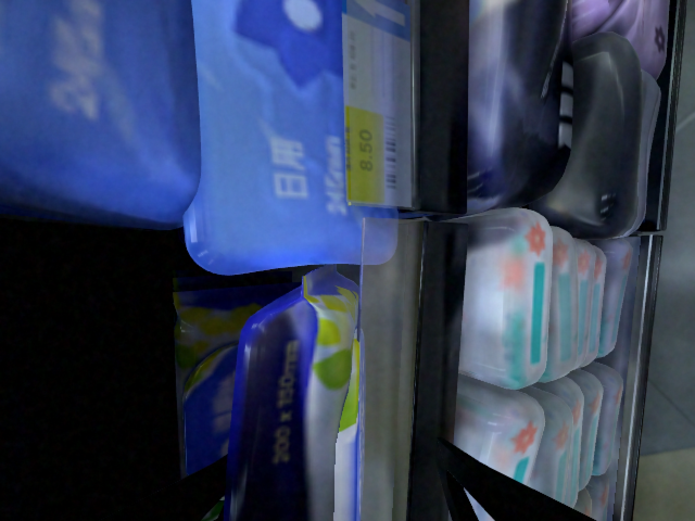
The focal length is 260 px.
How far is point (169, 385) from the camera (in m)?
0.416
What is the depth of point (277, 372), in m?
0.099
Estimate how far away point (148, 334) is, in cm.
39.6
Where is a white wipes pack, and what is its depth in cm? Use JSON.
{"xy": [565, 313], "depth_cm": 19.2}
